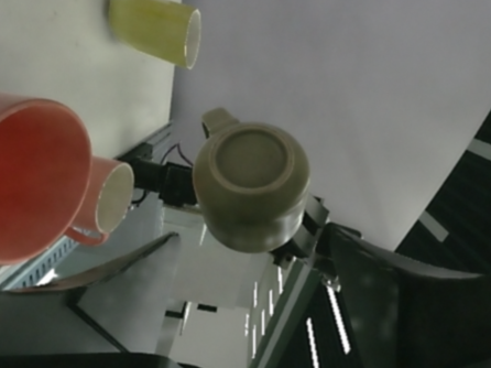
Query: how far left-right is the surface at (183,64) relative to the hand
Use a full sentence.
Result: Seen from the wrist camera, the surface at (183,64) is offset from the fingertips by 110 mm to the left.
Query: how far left-right is the light green cup near (173,41) relative to the hand
Use a full sentence.
Result: Seen from the wrist camera, the light green cup near (173,41) is offset from the fingertips by 114 mm to the left.
Query: how far left-right is the surface at (150,32) relative to the hand
Use a full sentence.
Result: Seen from the wrist camera, the surface at (150,32) is offset from the fingertips by 145 mm to the left.
Query: how far left-right is the surface at (80,214) relative to the hand
Use a full sentence.
Result: Seen from the wrist camera, the surface at (80,214) is offset from the fingertips by 173 mm to the left.
Query: What's the approach distance from the fingertips to the light green cup near (173,41)? Use a full sentence.
Result: The remaining forward travel before the fingers are even with the light green cup near (173,41) is 323 mm.
Query: distance from camera to the surface at (183,64)? Use a full sentence.
Result: The distance from the camera to the surface at (183,64) is 395 mm.
Query: Approach-axis distance from fingertips to the surface at (150,32), please. Use a full sentence.
Result: The surface at (150,32) lies ahead of the gripper tips, along the gripper axis, by 328 mm.
Query: What is the remaining forward travel for the fingers to reach the surface at (80,214)? Use a full sentence.
Result: Ignoring sideways offset, the surface at (80,214) is ahead of the fingertips along the approach axis by 76 mm.
